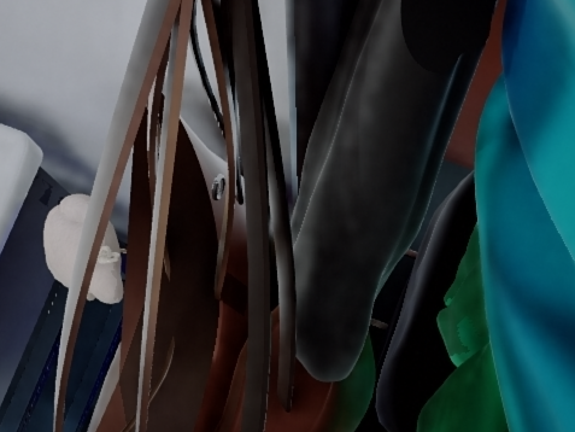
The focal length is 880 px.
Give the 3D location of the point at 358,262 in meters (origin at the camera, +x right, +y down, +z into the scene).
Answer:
(0.021, 0.014, 0.266)

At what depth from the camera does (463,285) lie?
20.76 inches

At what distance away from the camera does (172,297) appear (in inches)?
17.02

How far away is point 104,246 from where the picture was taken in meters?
0.497

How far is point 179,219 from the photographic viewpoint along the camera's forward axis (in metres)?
0.445

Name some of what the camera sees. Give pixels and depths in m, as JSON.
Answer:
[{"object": "brown leather bag", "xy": [159, 350], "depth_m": 0.425}]

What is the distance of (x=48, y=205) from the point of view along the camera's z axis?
770 millimetres

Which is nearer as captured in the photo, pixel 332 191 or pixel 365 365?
pixel 332 191

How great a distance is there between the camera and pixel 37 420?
1.190 m

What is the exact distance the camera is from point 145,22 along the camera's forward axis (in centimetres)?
20.3

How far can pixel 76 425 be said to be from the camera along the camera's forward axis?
46.29 inches

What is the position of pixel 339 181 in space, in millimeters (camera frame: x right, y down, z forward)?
(14, -10, 246)

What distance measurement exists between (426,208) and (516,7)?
0.251ft

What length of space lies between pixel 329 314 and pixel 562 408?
171mm

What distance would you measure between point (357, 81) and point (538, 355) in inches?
3.17

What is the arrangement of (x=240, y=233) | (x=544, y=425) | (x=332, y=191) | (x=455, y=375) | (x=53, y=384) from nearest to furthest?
(x=544, y=425), (x=332, y=191), (x=455, y=375), (x=240, y=233), (x=53, y=384)

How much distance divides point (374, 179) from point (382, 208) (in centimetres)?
1.4
